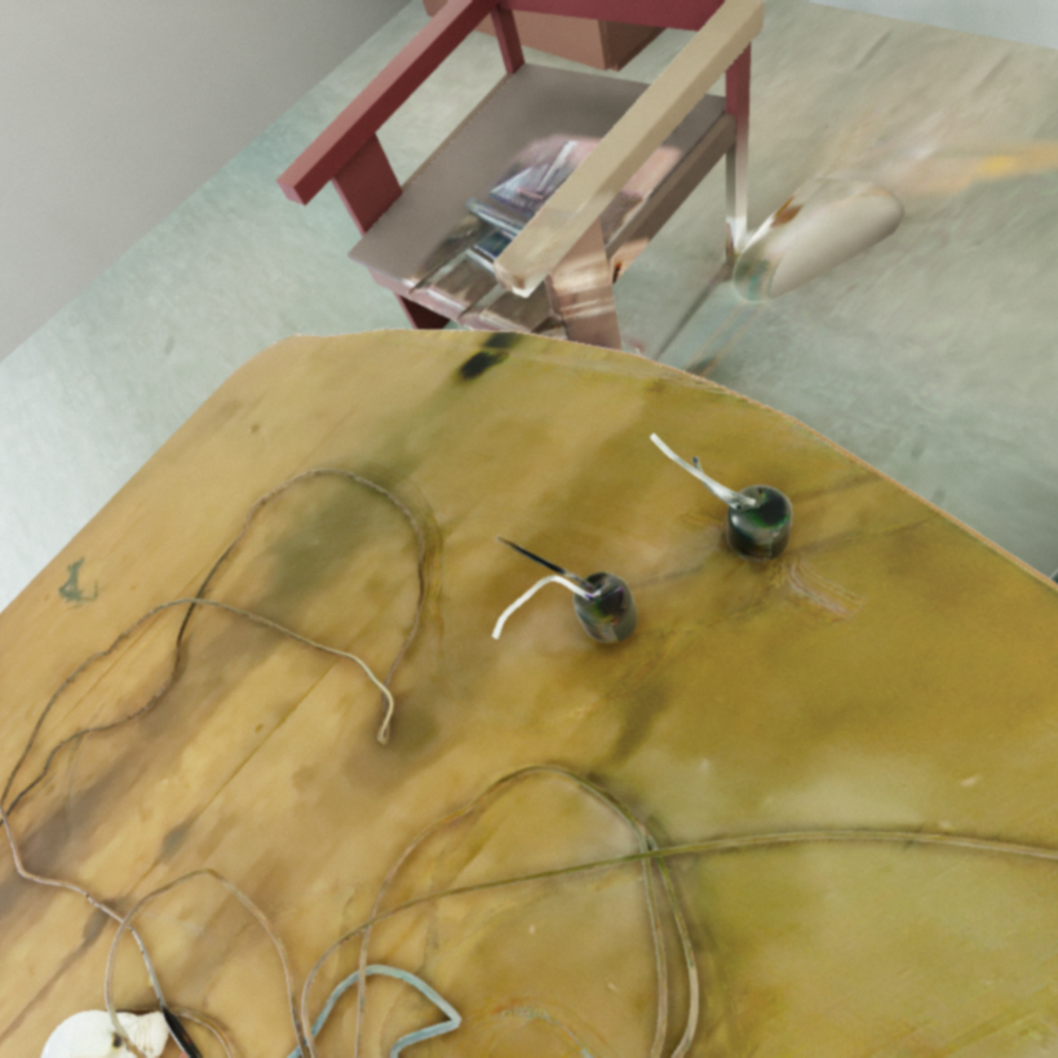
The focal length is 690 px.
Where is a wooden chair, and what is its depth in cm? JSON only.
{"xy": [557, 248], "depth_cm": 103.3}
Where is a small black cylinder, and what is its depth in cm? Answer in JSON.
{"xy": [615, 601], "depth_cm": 43.0}
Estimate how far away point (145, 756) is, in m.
0.556
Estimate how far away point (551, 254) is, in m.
1.030
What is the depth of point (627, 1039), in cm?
36.8
